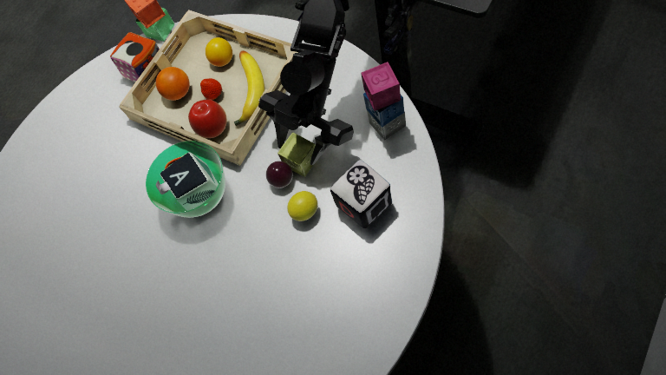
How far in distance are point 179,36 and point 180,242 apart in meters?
0.493

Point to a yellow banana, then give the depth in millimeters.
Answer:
(253, 86), 1168 millimeters

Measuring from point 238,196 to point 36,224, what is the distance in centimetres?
43.9

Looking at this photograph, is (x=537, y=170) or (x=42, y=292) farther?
(x=537, y=170)

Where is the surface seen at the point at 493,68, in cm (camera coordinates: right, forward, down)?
(58.2, 200.1, -43.2)

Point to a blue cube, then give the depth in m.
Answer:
(381,115), 1.033 m

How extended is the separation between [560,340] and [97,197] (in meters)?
1.300

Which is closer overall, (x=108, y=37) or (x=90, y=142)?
(x=90, y=142)

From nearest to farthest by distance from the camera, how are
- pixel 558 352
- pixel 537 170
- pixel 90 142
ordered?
pixel 90 142
pixel 558 352
pixel 537 170

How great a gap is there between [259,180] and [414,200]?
12.32 inches

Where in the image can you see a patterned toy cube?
(138, 59)

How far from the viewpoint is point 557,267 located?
5.509ft

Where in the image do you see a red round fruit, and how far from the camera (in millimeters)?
[212,116], 1122 millimeters

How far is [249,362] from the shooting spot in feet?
3.188

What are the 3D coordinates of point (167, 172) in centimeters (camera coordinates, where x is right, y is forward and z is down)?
(-31.6, 105.9, -2.9)

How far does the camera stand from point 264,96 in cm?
105.4

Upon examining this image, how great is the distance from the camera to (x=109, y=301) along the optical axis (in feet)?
3.483

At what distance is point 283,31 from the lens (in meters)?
1.274

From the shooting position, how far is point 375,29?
2160 millimetres

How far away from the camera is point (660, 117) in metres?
1.819

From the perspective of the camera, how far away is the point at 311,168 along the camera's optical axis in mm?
1113
